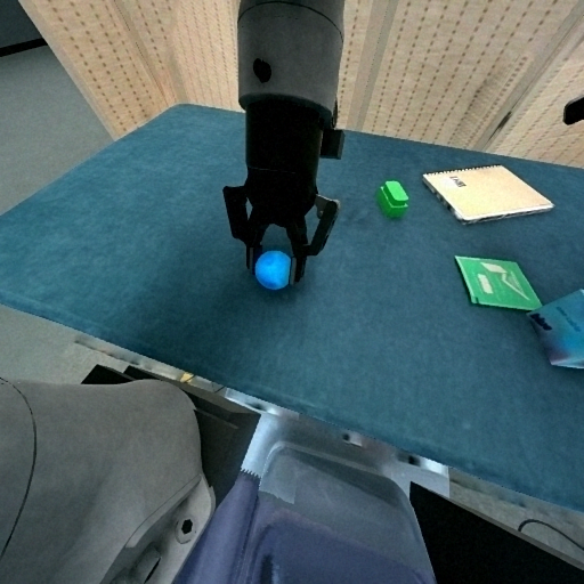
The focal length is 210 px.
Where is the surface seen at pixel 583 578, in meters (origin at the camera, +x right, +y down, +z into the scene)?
(0.268, 0.264, 0.190)

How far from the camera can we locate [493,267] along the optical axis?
33.2cm

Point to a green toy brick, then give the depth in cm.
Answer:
[391, 196], 38.0 cm

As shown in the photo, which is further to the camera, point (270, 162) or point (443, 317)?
point (443, 317)

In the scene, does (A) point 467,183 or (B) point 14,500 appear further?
(A) point 467,183

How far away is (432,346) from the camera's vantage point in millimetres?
270

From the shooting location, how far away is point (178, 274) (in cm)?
31.7

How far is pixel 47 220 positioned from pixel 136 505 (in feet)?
1.636

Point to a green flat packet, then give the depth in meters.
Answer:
[508, 277], 0.320 meters

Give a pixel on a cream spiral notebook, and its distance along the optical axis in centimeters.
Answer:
[484,197], 42.1 centimeters

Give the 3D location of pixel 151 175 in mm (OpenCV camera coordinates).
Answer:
(-307, -255, 450)

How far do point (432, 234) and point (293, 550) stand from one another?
492mm

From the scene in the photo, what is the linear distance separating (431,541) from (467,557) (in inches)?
3.28

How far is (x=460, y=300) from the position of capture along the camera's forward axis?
12.07 inches

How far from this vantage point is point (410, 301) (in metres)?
0.303

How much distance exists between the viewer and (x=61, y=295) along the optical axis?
293 millimetres

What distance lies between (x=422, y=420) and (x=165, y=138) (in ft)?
2.554

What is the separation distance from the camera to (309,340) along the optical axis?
0.269 metres

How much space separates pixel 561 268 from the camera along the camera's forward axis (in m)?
0.344

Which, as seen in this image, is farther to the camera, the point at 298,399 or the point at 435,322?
the point at 435,322

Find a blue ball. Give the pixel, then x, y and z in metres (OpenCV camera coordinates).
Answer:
[278, 273], at (-0.016, -0.023, 0.248)
